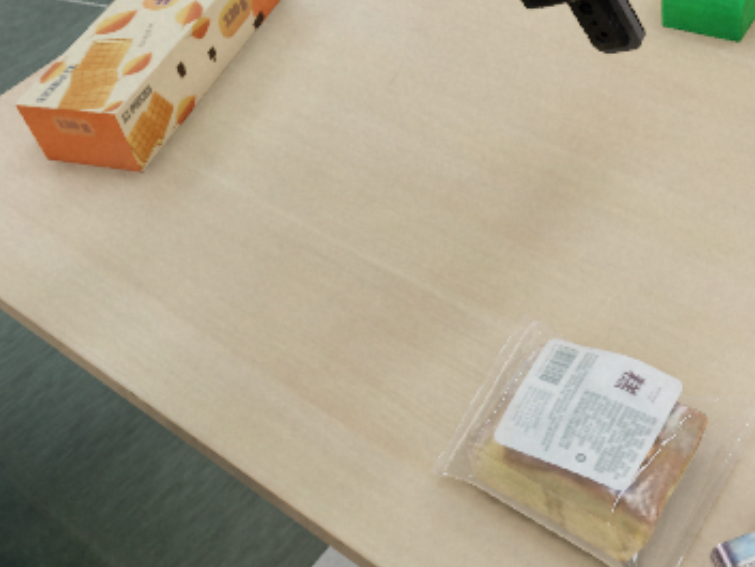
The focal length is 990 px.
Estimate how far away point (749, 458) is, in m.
0.49
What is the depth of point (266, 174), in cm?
68.9
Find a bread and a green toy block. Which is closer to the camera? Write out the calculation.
Bread: at (559, 441), depth ~ 45.1 cm
Green toy block: at (732, 7), depth ~ 70.8 cm
Depths: 45.1 < 70.8
Closer to the camera: bread
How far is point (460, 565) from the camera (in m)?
0.47
